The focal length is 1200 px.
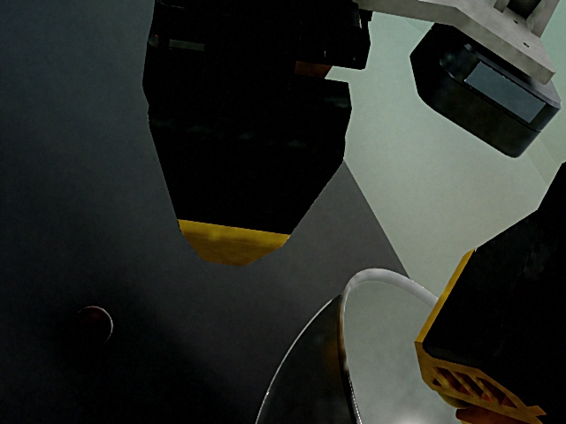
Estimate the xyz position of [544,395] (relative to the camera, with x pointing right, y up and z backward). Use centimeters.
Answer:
(6.1, -4.3, -27.9)

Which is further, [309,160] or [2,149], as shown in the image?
[2,149]

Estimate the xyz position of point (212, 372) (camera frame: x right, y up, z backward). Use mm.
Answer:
(-30, -67, -503)

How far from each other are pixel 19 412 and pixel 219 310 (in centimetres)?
17.2

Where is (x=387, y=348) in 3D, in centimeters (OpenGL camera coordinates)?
(4.3, -5.6, -49.4)

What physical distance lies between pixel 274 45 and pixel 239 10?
0.064 ft

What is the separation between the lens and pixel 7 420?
1.230 feet

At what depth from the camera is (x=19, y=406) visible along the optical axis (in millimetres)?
384

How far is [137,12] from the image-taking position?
2.240 feet

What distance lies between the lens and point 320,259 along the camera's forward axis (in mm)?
690

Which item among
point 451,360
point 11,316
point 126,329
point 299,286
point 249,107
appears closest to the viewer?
point 451,360

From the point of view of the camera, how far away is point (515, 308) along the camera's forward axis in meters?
0.258

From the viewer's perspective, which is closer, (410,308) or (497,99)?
(497,99)

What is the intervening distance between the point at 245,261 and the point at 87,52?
22.9 cm

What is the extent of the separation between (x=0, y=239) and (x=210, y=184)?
0.103m

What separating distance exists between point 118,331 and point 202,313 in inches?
2.87

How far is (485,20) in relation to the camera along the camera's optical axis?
1.217 feet

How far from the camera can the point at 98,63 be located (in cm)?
59.6

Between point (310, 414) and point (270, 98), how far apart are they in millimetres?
97

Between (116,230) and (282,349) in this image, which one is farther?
(282,349)

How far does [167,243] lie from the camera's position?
540 millimetres

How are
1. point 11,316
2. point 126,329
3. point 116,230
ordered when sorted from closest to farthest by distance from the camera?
1. point 11,316
2. point 126,329
3. point 116,230

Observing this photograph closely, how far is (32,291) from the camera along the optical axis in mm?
428
